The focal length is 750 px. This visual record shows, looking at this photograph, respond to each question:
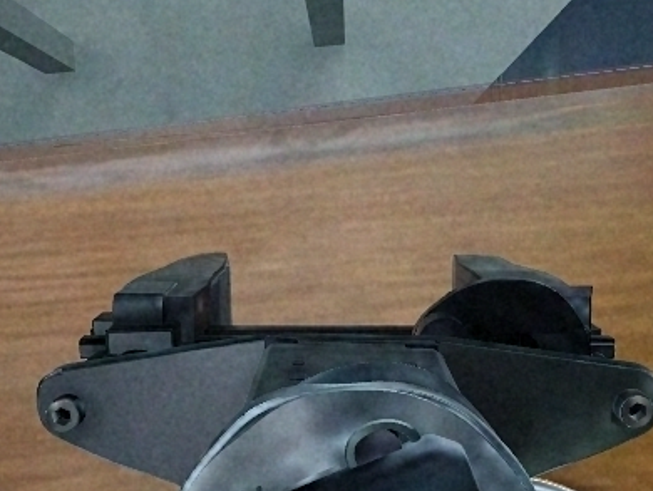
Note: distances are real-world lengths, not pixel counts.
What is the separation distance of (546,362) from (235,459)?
0.207 ft

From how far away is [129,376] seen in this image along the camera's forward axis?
119mm

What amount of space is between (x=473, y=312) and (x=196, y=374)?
0.047 m

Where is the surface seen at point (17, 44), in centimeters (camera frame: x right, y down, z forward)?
(-34.1, -22.2, 83.3)

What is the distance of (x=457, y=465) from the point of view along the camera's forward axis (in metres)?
0.067

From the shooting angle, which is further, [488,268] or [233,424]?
[488,268]

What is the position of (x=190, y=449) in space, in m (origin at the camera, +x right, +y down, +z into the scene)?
(-0.022, 0.033, 0.122)

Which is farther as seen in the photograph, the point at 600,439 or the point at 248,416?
the point at 600,439

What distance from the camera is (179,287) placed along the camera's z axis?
0.142 m

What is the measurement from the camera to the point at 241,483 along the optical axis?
7.4cm

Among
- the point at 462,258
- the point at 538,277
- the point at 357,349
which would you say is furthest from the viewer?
the point at 462,258

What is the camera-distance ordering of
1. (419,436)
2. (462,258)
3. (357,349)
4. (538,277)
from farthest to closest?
(462,258) → (538,277) → (357,349) → (419,436)

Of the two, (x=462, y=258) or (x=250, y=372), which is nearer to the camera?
(x=250, y=372)

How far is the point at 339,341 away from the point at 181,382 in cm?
2.6

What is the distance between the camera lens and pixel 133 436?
0.398 feet

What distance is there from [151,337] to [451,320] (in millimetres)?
52

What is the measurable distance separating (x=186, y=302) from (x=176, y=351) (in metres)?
0.018

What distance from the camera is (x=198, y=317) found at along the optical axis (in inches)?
5.47

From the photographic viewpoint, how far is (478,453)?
7.3 cm

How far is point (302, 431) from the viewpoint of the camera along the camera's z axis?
2.85 inches

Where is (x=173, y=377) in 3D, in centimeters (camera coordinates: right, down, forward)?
(-2.5, 2.1, 11.9)

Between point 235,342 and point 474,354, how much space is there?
0.038 m

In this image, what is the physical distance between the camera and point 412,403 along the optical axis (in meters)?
0.073
